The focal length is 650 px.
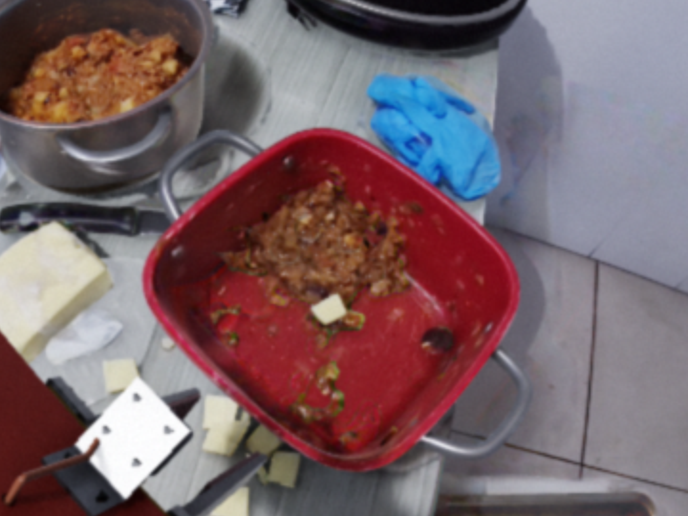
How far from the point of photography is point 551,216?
5.896 ft

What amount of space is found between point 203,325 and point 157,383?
0.064 m

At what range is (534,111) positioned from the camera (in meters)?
1.498

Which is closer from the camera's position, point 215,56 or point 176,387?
point 176,387

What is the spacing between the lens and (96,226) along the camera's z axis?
1.901 feet

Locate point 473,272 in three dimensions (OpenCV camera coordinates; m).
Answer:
(0.112, 0.012, 0.558)

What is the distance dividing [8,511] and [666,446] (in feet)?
6.022

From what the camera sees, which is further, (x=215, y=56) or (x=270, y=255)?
(x=215, y=56)

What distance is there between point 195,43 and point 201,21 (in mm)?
48

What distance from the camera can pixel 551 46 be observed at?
1.329 m

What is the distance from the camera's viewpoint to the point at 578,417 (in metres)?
1.629

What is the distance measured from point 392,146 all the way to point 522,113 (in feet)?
3.099

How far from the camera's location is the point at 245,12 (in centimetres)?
78.5

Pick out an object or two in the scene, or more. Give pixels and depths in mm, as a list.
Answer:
- black electric pan [434,39]: 750 mm
- meat filling [341,276]: 586 mm

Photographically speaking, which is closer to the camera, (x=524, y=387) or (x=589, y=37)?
(x=524, y=387)

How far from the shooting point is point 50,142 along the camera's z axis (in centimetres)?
51.4

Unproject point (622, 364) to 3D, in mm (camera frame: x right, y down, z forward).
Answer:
(802, 289, 1737)

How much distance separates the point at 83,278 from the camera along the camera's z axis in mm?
523
